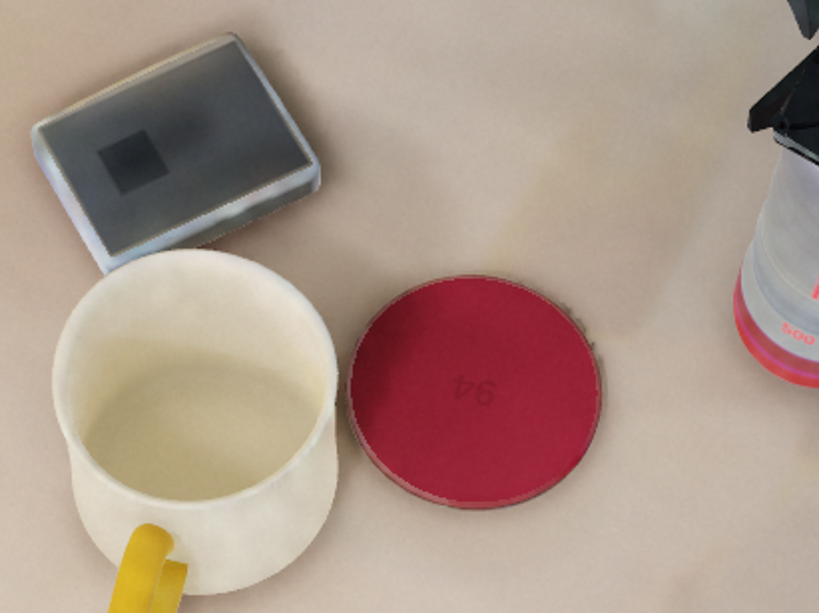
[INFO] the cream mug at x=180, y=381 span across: 9.2 centimetres
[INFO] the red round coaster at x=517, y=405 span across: 9.5 centimetres
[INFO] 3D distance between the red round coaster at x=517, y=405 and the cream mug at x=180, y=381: 12.4 centimetres
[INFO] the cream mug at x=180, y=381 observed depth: 97.2 centimetres
